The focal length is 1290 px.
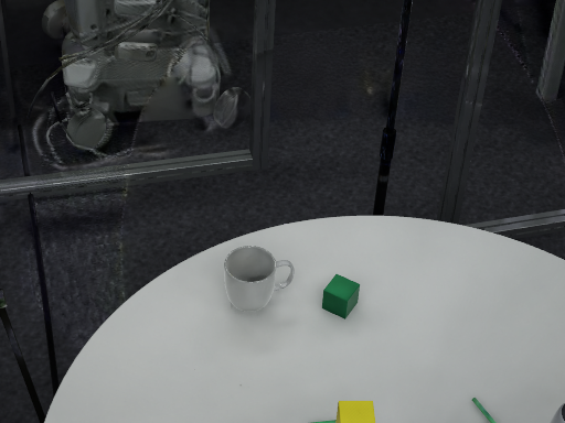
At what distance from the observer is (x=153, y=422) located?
7.016 feet

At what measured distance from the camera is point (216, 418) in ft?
7.056

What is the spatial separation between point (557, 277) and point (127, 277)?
1326mm

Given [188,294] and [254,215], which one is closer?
[188,294]

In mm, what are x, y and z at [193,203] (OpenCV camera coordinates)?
(-247, -23, 3584)

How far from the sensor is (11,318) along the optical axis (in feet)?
10.664

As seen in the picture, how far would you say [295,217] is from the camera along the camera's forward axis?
3.561 meters

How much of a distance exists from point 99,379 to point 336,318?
436mm

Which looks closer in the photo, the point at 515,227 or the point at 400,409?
the point at 400,409

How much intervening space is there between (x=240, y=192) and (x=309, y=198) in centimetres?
19.6

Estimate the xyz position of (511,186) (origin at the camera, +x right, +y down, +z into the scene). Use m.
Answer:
(0.656, -0.071, 3.692)

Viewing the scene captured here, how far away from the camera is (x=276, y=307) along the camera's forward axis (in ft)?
7.657

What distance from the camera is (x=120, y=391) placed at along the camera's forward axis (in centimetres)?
218.1

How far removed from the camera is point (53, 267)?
3385mm

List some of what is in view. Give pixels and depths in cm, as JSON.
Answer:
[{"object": "green cube", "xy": [332, 301], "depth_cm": 230.8}, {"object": "white mug", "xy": [246, 290], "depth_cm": 225.7}]

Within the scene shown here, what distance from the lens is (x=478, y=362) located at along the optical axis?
2262 mm

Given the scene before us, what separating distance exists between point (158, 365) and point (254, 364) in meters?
0.166
